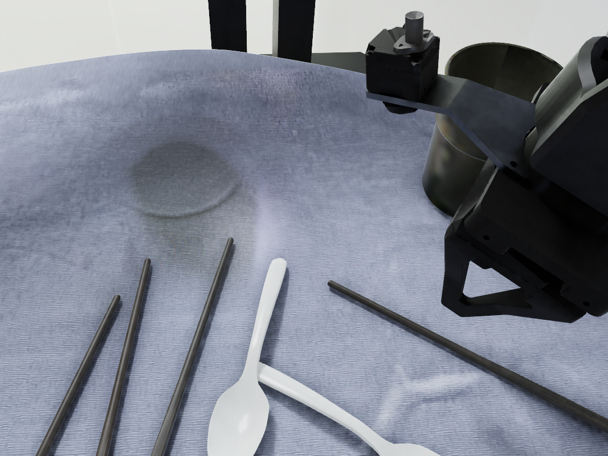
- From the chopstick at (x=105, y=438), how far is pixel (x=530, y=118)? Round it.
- 27 centimeters.
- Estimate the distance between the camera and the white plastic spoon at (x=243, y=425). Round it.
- 32 centimeters.
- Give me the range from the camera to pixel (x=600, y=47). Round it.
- 21 centimeters.
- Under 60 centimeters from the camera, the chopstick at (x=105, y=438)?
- Yes.
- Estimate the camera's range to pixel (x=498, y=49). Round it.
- 41 centimeters.
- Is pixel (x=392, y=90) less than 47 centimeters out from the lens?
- Yes.
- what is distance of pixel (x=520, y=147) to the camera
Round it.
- 24 centimeters.
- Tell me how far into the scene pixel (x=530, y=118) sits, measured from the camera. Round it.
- 25 centimeters.
